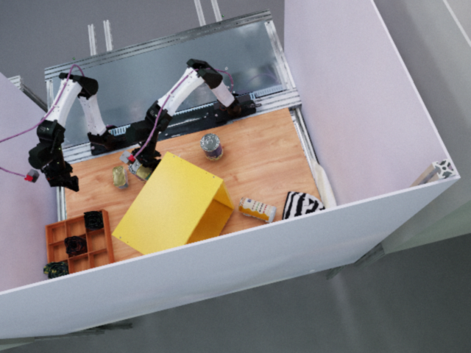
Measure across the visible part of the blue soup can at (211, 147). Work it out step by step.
Physical span ~ 8.4 cm
Endpoints: (203, 151), (220, 143)
Apparent span = sqrt((220 - 203)**2 + (151 - 143)**2) = 19 px
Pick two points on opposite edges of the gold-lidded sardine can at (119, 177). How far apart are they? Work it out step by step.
Physical span ~ 10.5 cm
Endpoints: (118, 166), (121, 188)
Apparent span = sqrt((121 - 118)**2 + (188 - 166)**2) = 22 px
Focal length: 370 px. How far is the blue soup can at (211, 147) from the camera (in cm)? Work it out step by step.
Distance from the camera = focal length * physical span / apparent span = 370 * 8.4 / 19 = 163.6 cm
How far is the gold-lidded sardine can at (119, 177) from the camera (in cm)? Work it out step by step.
Distance from the camera = focal length * physical span / apparent span = 370 * 10.5 / 22 = 176.6 cm
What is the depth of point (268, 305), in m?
2.178
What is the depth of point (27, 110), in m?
1.735
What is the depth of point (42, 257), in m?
1.561
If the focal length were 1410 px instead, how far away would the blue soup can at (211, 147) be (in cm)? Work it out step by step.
Distance from the camera = focal length * physical span / apparent span = 1410 * 8.4 / 19 = 623.4 cm
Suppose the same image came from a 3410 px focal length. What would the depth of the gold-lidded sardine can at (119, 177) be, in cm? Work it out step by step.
Distance from the camera = focal length * physical span / apparent span = 3410 * 10.5 / 22 = 1627.5 cm
